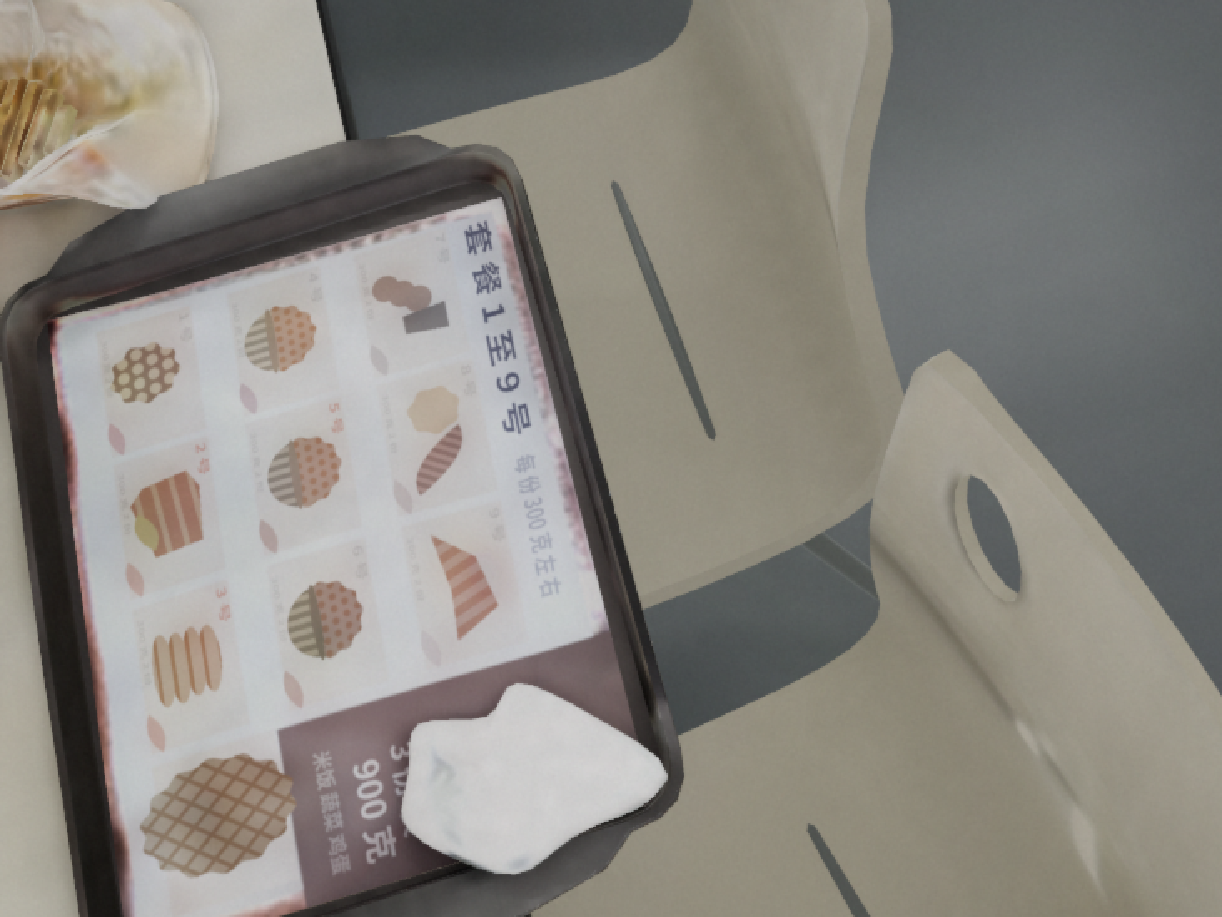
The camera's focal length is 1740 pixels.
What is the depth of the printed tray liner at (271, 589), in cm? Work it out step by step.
True size ≈ 25.7 cm
Edge pixels: (87, 636), (580, 513)
Size in the image = √((580 - 87)² + (636 - 513)²) = 508 px
Depth = focal length × true size / size in the image = 1740 × 25.7 / 508 = 88.0 cm
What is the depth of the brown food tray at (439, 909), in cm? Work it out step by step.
True size ≈ 29.4 cm
Edge pixels: (38, 643), (607, 485)
Size in the image = √((607 - 38)² + (643 - 485)²) = 591 px
Depth = focal length × true size / size in the image = 1740 × 29.4 / 591 = 86.6 cm
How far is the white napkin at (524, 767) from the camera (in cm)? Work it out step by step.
True size ≈ 10.5 cm
Edge pixels: (410, 832), (605, 723)
Size in the image = √((605 - 410)² + (832 - 723)²) = 223 px
Depth = focal length × true size / size in the image = 1740 × 10.5 / 223 = 81.9 cm
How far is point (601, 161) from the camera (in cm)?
134.3
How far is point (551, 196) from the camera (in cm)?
133.2
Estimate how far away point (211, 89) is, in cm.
99.3
